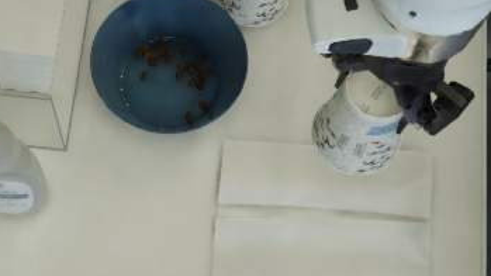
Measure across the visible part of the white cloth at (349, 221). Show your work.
Real size ≈ 23.2 cm
Edge pixels: (218, 217), (429, 224)
Size in the image = √((429 − 218)² + (224 − 217)²) = 211 px
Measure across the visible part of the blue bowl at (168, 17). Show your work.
Real size ≈ 17.6 cm
Edge pixels: (90, 61), (248, 61)
Size in the image = 248 − 90 = 158 px
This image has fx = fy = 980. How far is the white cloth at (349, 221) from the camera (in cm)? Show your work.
Depth = focal length × real size ÷ size in the image = 980 × 23.2 ÷ 211 = 107.8 cm
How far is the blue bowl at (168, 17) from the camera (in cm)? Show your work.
Depth = focal length × real size ÷ size in the image = 980 × 17.6 ÷ 158 = 109.2 cm
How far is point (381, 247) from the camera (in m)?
1.082
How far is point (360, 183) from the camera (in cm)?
110.0
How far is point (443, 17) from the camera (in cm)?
67.4
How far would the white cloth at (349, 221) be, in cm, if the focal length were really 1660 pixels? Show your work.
Depth = focal length × real size ÷ size in the image = 1660 × 23.2 ÷ 211 = 182.5 cm
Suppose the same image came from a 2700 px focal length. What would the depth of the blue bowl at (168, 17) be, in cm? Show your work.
Depth = focal length × real size ÷ size in the image = 2700 × 17.6 ÷ 158 = 300.8 cm
